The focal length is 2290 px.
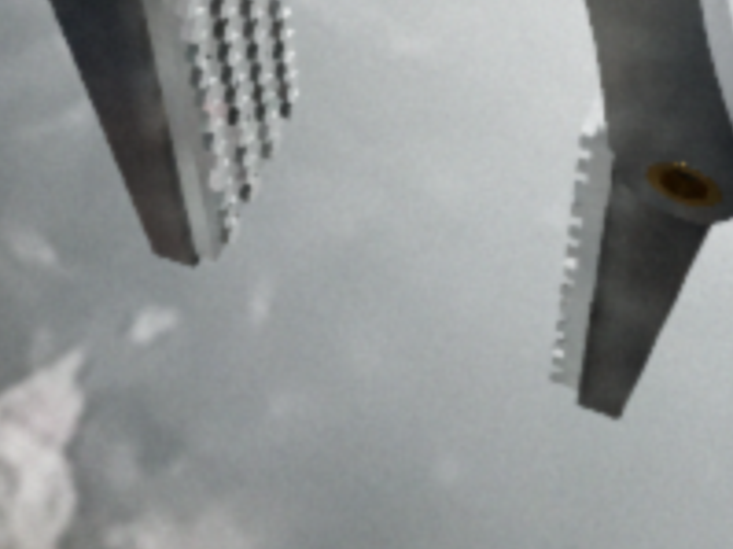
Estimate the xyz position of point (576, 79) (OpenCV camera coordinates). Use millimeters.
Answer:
(30, -28, 327)

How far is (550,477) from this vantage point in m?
0.302

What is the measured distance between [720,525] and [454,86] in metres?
0.074

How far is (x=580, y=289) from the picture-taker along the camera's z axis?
20.7cm

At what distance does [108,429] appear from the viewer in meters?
0.307

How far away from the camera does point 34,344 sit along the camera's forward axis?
312mm

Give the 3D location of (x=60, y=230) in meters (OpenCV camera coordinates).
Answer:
(-0.042, -0.006, 0.319)

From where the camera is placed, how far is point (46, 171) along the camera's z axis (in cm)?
32.3

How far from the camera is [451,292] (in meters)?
0.314

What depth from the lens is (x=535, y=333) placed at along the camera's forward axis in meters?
0.311

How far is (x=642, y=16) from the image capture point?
0.152 m

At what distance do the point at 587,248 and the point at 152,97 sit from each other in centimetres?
4.1

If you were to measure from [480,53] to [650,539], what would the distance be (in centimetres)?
7.6

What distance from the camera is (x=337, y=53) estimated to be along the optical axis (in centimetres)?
33.0

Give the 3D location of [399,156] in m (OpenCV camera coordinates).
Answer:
(0.005, -0.017, 0.323)
